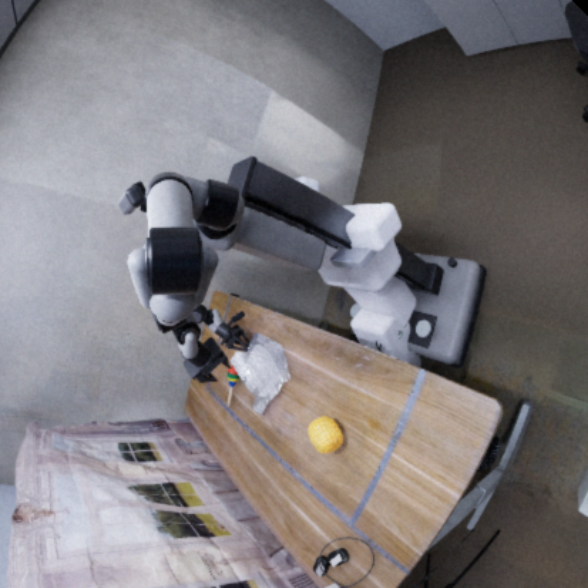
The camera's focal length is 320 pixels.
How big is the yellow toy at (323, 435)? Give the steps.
Real span ≈ 8.1 cm
Edge pixels: (311, 441), (338, 428)
Span in the image = sqrt((338 - 311)^2 + (441 - 428)^2) = 30 px
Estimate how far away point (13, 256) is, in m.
1.156
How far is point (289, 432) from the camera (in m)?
1.013
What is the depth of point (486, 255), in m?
1.220
